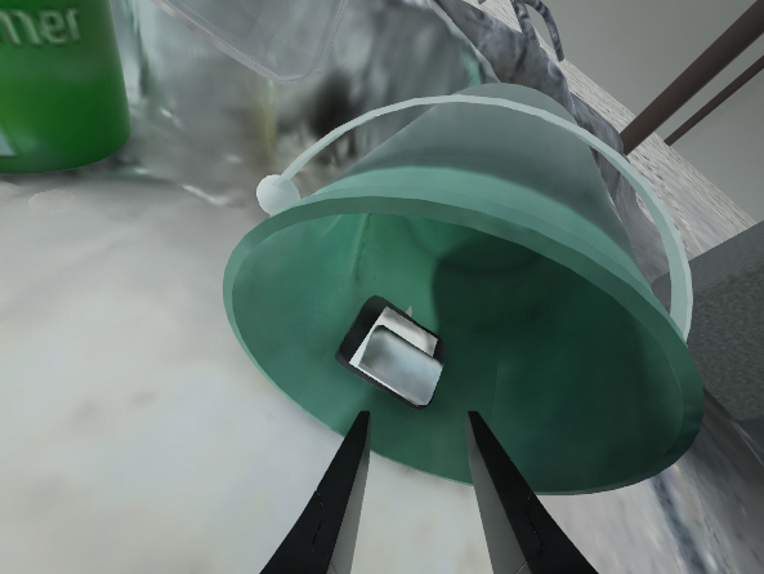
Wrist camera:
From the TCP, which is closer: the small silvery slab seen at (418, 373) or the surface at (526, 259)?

The small silvery slab seen at (418, 373), it's closer.

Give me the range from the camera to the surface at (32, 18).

Maybe 17.1 centimeters.

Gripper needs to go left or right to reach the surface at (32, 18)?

Left.

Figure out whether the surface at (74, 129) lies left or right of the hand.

Easy: left.

